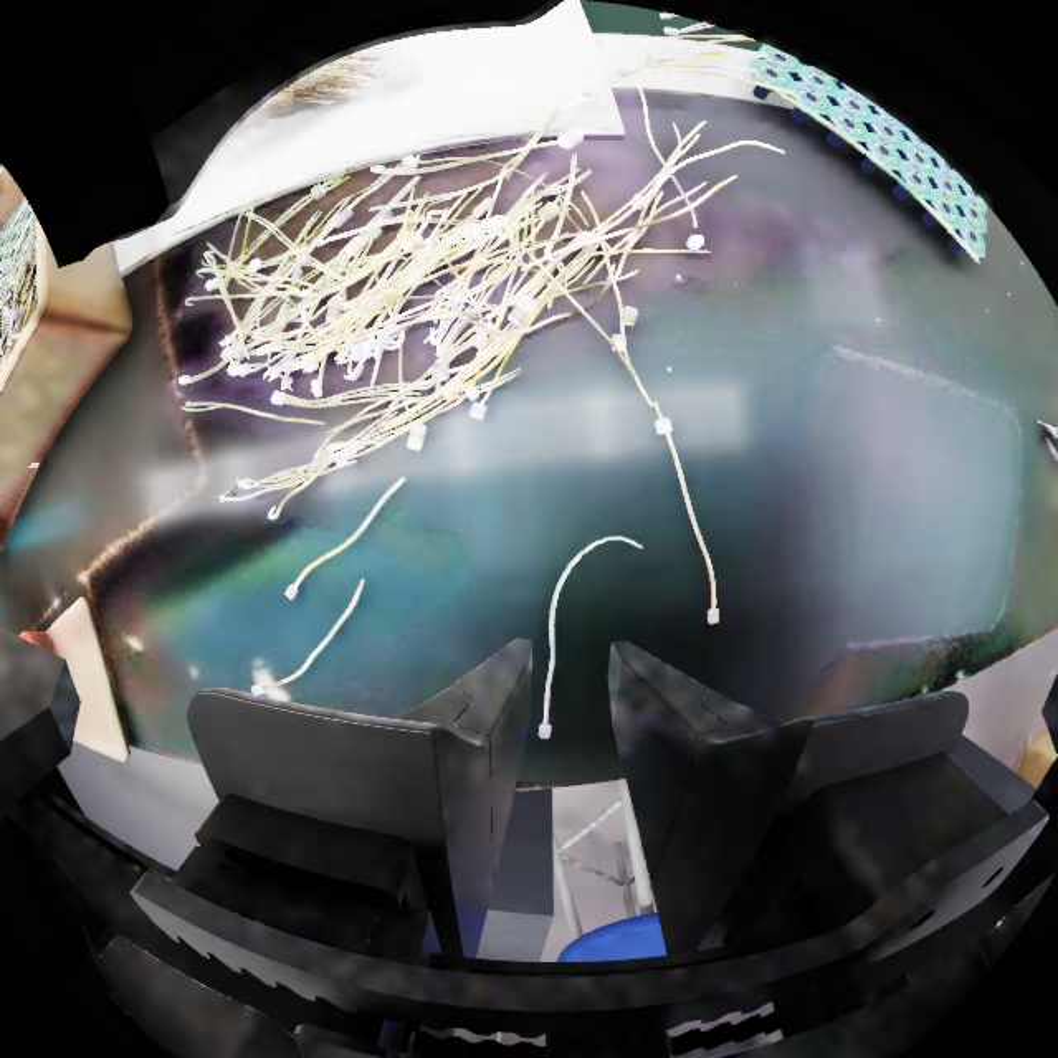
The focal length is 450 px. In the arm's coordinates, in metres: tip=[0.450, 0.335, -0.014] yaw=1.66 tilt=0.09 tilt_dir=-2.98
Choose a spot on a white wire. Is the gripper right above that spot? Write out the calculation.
White wire: at (543, 728)
Going straight down, the gripper lands at: (564, 618)
Error right in the image: about -0.006 m
Error up in the image: about -0.040 m
Image right, in the arm's axes = (cos(yaw), sin(yaw)) = (cos(1.66), sin(1.66)) = (-0.089, 0.996)
Image up, in the arm's axes = (-sin(yaw), cos(yaw)) = (-0.996, -0.089)
Move = error right * image right + error up * image up = -0.006 * (-0.089, 0.996) + (-0.040) * (-0.996, -0.089) = (0.040, -0.002) m
New position = tip + move = (0.450, 0.335) + (0.040, -0.002) = (0.490, 0.333) m
Distance to move = sqrt(0.040^2 + (-0.002)^2) = 0.040 m
Lined up (within 0.02 m)? 0.040 >= 0.02, so no
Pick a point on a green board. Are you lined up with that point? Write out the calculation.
Green board: at (910, 185)
Going straight down, the gripper lands at: (564, 618)
Error right in the image: about 0.137 m
Error up in the image: about 0.175 m
Image right, in the arm's axes = (cos(yaw), sin(yaw)) = (cos(1.66), sin(1.66)) = (-0.089, 0.996)
Image up, in the arm's axes = (-sin(yaw), cos(yaw)) = (-0.996, -0.089)
Move = error right * image right + error up * image up = 0.137 * (-0.089, 0.996) + 0.175 * (-0.996, -0.089) = (-0.186, 0.121) m
New position = tip + move = (0.450, 0.335) + (-0.186, 0.121) = (0.264, 0.456) m
Distance to move = sqrt((-0.186)^2 + 0.121^2) = 0.222 m
Lined up (within 0.02 m)? 0.222 >= 0.02, so no
